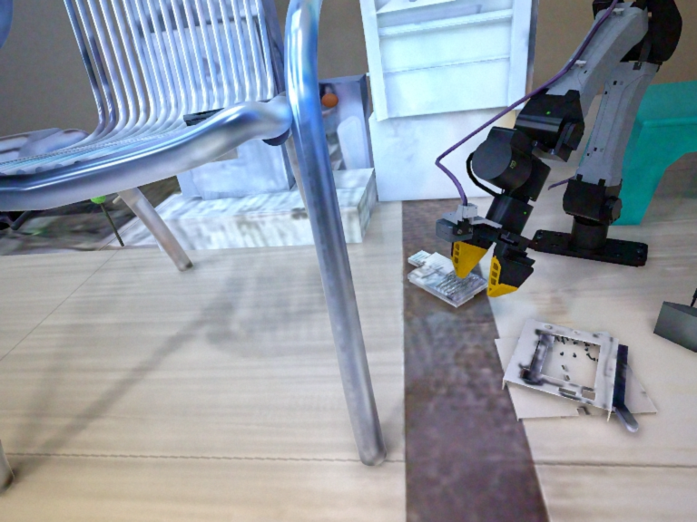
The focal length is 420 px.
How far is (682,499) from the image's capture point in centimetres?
44.4

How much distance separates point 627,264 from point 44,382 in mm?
1087

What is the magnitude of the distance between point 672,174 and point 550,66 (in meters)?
0.868

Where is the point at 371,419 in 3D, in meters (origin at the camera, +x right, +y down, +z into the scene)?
(0.028, 0.192, 0.507)

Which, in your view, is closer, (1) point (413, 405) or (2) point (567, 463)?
(2) point (567, 463)

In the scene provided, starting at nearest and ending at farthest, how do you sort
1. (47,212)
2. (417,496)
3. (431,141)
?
(417,496), (431,141), (47,212)

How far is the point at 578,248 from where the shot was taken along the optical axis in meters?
0.812

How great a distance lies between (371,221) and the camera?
3.558 feet

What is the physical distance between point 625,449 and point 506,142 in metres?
0.398

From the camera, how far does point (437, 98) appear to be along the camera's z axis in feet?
3.208

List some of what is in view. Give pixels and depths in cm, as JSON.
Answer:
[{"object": "metal chair", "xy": [197, 139], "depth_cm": 36.6}]

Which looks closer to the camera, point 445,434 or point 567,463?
point 567,463

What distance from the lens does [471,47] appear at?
906 millimetres

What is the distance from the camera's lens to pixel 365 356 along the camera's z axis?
0.501 metres

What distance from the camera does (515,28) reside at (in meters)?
0.841

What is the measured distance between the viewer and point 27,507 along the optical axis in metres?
0.551

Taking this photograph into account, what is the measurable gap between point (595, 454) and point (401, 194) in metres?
0.786

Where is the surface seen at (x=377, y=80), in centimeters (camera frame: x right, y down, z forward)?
(6.5, -41.2, 95.1)
